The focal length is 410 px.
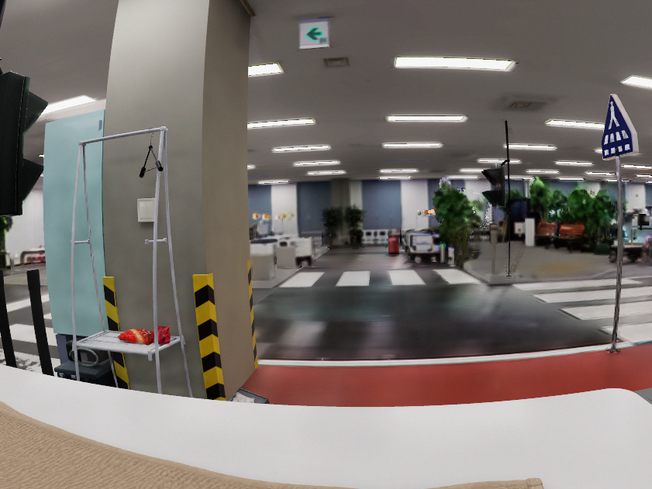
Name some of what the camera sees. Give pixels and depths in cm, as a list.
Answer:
- rack [150,351]: 182.9 cm

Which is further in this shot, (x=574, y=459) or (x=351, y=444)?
(x=351, y=444)

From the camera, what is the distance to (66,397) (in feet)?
1.792

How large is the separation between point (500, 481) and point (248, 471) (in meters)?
0.261

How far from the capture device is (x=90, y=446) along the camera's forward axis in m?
0.398

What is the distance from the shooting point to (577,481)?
1.027 feet

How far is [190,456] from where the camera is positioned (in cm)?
42.1

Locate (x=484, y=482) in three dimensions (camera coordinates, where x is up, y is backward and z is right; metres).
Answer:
(-0.222, -0.318, 0.145)

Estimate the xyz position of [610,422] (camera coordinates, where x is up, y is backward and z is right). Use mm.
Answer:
(-233, -408, 365)

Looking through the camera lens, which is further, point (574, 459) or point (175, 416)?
point (175, 416)

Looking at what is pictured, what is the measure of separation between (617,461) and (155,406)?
2.014 ft

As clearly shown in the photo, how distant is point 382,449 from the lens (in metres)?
0.436

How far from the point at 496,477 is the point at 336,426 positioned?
0.218m

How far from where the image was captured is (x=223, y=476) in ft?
1.220

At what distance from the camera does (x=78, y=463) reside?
14.27 inches

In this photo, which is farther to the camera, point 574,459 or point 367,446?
point 367,446

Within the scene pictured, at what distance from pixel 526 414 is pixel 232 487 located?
38.3 cm

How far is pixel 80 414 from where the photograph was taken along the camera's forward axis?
1.629 ft
